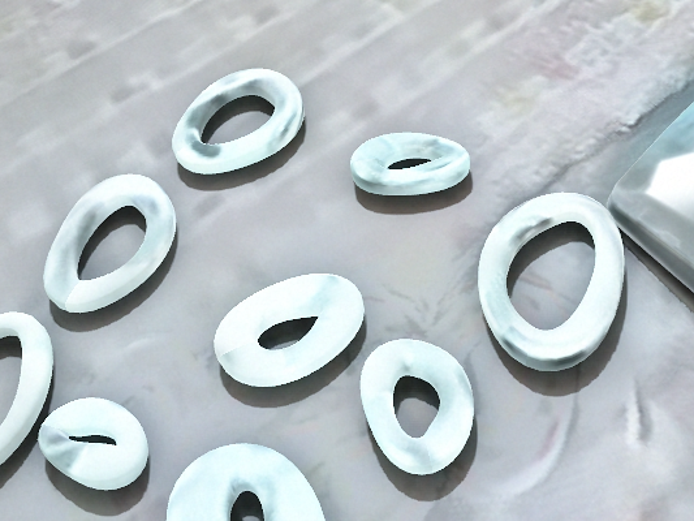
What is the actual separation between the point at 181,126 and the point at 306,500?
0.12 metres

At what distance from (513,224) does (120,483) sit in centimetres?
12.1

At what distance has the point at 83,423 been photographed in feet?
0.68

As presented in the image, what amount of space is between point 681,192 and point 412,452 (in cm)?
9.8

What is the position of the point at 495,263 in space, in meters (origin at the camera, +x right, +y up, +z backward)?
(0.039, -0.001, -0.213)

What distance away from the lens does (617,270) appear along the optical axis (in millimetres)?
207

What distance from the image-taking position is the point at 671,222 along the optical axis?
20.7cm

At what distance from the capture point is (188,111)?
255 mm

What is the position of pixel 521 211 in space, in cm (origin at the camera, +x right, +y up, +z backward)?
(4.8, 1.3, -22.0)

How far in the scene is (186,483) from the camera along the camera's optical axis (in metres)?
0.20

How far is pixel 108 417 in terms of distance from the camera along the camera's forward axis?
20.6cm

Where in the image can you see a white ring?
(65,263)

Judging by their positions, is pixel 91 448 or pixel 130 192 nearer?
pixel 91 448

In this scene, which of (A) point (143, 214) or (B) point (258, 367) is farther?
(A) point (143, 214)

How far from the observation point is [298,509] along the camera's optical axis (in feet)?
0.62

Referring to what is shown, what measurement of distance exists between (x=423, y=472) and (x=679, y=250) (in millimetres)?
85

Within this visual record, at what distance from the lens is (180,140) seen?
24.9 centimetres
